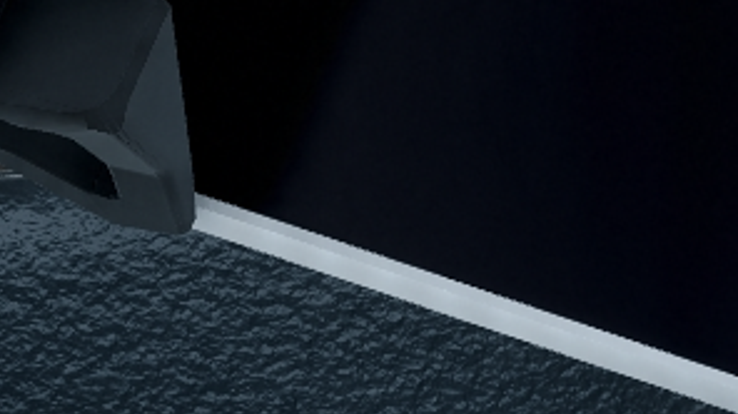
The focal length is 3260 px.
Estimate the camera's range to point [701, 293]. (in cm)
49.7 centimetres

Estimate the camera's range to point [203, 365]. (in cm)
61.3 centimetres

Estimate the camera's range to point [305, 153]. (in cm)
50.6 centimetres

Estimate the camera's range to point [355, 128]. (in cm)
50.8 centimetres

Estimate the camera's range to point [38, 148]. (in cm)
48.7 centimetres

